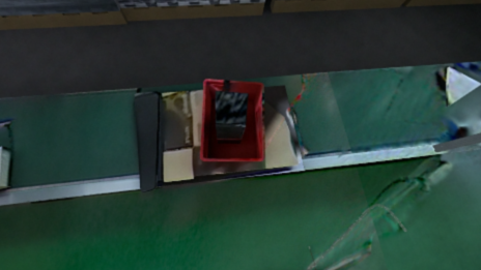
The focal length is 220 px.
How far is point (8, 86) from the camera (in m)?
1.632
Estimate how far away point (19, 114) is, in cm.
80.0
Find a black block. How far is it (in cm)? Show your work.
Pixel: (228, 115)
Edge pixels: (215, 117), (246, 117)
Size in pixels = 246 - 215 = 31 px
True size ≈ 8.4 cm
Distance = focal length · true size / size in pixels = 220 · 8.4 / 31 = 59.6 cm
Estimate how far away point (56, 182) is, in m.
0.725
